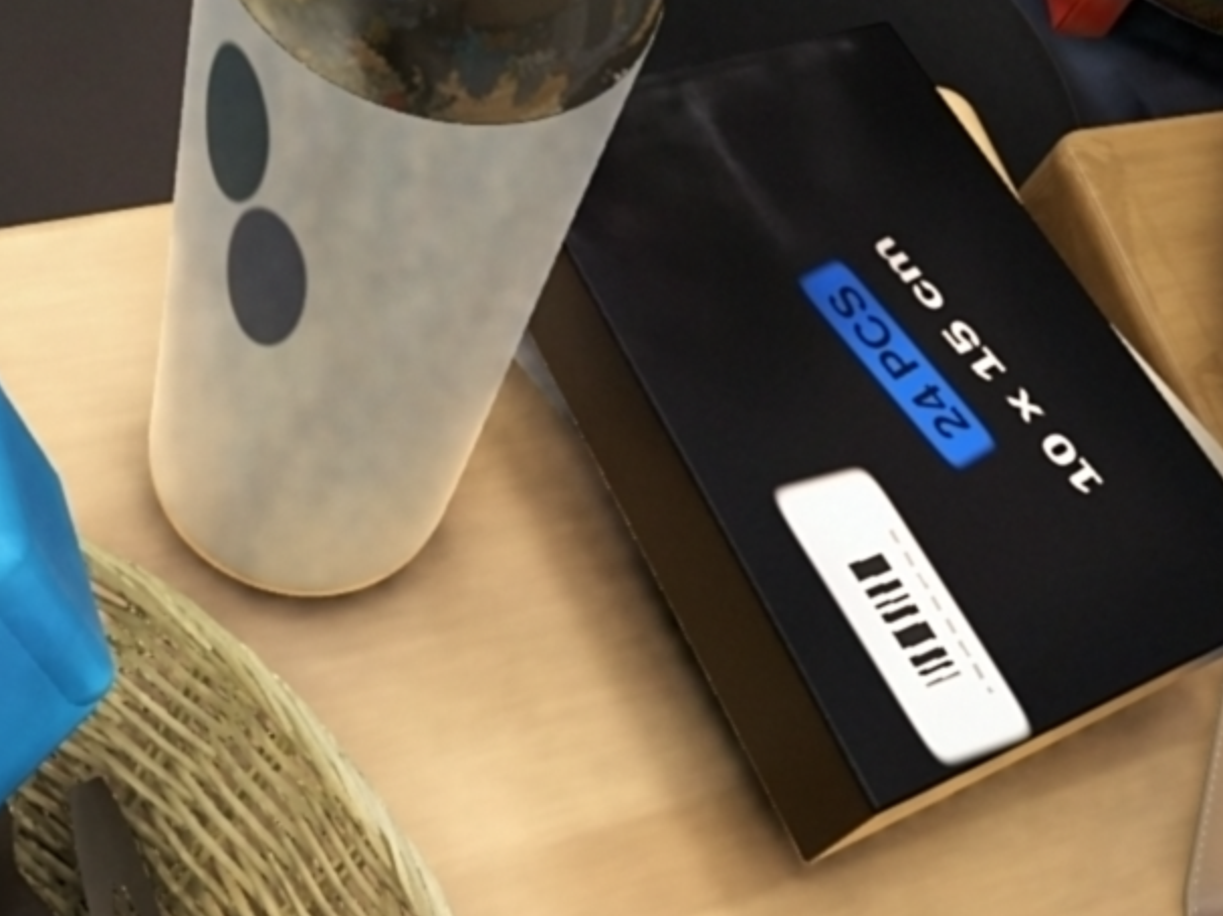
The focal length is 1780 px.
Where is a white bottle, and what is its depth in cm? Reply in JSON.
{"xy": [309, 459], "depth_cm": 34.4}
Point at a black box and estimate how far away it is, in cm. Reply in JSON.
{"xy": [973, 426], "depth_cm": 41.4}
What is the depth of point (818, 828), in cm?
38.5
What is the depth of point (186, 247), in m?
0.32
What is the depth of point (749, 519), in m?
0.38
